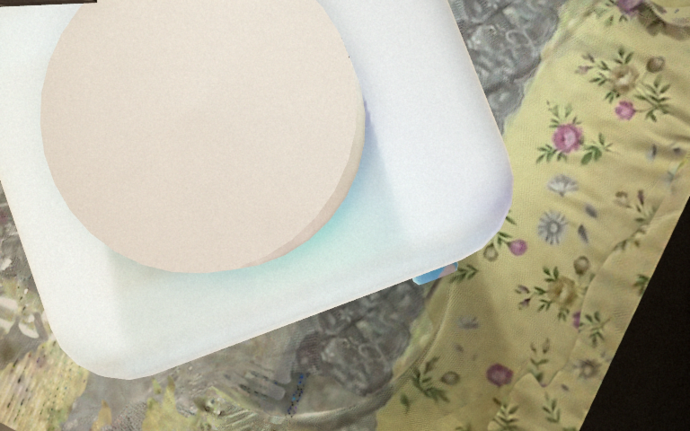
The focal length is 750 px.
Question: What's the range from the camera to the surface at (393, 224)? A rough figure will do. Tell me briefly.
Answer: 25 centimeters, roughly.

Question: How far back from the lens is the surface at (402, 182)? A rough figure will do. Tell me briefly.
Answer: 25 centimeters or so.

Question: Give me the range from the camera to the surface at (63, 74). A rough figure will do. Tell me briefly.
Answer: 23 centimeters or so.

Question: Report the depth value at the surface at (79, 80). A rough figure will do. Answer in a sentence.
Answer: The camera is 22 centimeters from the surface at (79, 80).

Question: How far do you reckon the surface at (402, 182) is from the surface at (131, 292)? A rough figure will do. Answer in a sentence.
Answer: I get 10 centimeters.

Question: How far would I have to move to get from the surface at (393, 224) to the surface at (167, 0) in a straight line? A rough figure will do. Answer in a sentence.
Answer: I get 10 centimeters.

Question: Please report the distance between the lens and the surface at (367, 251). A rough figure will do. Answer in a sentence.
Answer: That's 25 centimeters.

